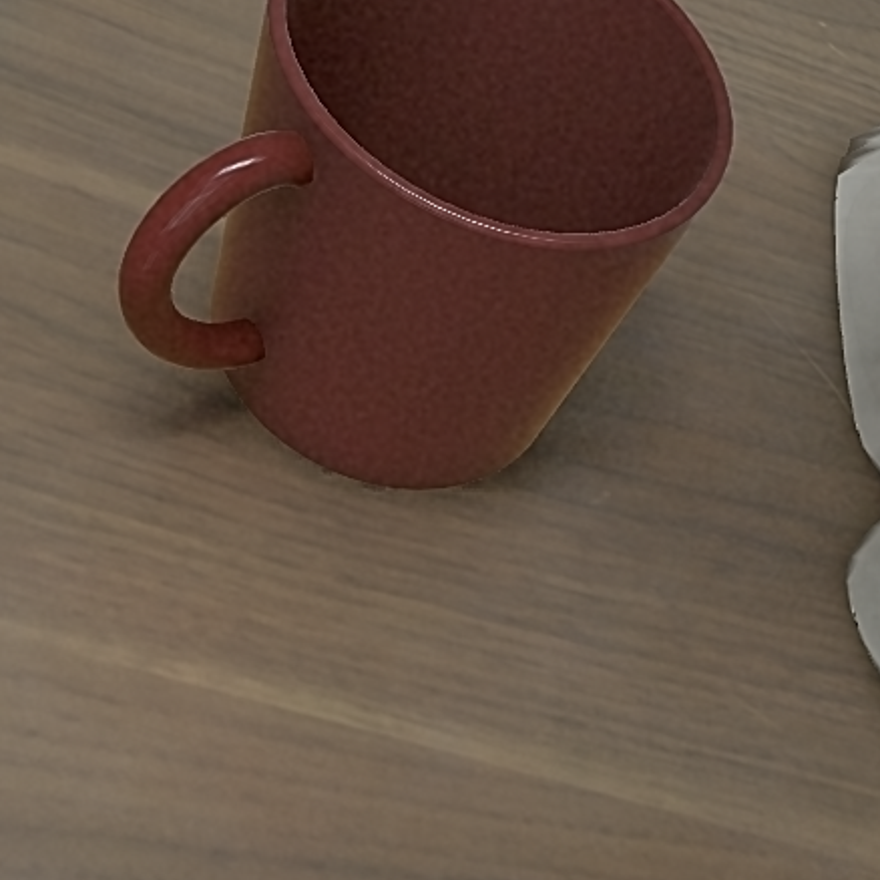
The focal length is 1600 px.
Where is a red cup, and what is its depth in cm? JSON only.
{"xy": [471, 77], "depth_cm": 32.7}
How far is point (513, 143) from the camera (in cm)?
33.6
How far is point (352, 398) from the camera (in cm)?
29.9
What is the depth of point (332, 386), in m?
0.298
